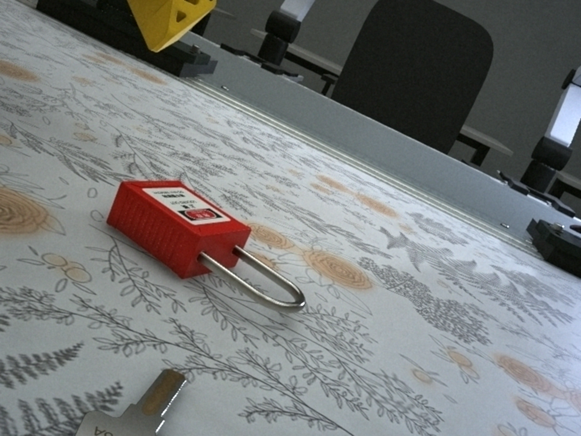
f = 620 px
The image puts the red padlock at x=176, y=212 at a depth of 24.8 cm.
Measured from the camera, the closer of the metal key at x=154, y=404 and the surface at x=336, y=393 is the metal key at x=154, y=404.
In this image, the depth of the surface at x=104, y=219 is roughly 26.2 cm.
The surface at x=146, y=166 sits 35.0 cm from the camera.
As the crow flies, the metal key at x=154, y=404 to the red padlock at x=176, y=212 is 10.0 cm.
